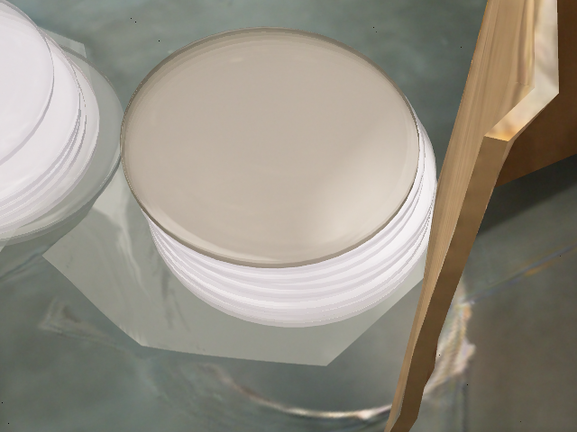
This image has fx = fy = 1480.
The brown box at (499, 96) sits 0.259 m from the camera.
In the real scene, point (542, 114) and the brown box at (499, 96) are separated by 0.150 m, point to point.
The distance between the lens and the disc at (226, 188) is 0.408 m.
Taking depth into account, the disc at (226, 188) and point (513, 129) are 0.179 m apart.
The camera is separated from point (513, 129) by 0.237 m.
Measured from the camera, point (521, 108) is 0.238 m away.
